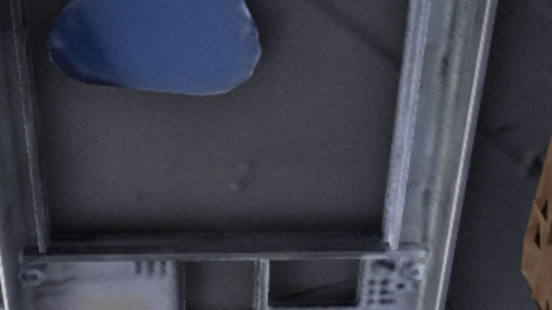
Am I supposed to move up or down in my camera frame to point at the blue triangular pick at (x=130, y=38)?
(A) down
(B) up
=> (B) up
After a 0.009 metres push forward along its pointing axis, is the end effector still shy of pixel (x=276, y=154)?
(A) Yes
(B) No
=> (A) Yes
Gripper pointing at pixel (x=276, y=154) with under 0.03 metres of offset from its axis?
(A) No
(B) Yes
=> (B) Yes
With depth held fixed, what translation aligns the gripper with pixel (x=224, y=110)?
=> right: 0.001 metres / up: 0.000 metres
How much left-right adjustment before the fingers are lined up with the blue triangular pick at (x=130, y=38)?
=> left: 0.013 metres
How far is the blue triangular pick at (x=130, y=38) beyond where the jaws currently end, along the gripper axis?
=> 0.018 metres
